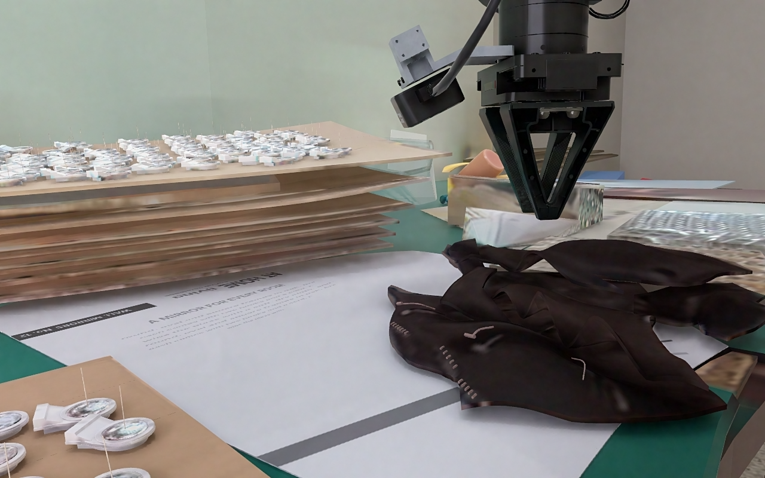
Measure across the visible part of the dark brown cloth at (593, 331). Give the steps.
Real span ≈ 18.5 cm
Edge pixels: (389, 330), (753, 332)
Apparent span = √((753 - 389)² + (332 - 330)²) = 364 px
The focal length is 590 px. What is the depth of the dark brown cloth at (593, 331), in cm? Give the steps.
Depth = focal length × real span / apparent span = 590 × 18.5 / 364 = 30.0 cm
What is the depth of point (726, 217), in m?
0.69
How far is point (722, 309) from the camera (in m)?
0.31
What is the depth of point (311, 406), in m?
0.25
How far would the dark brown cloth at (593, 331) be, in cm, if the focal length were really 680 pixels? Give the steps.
Depth = focal length × real span / apparent span = 680 × 18.5 / 364 = 34.6 cm
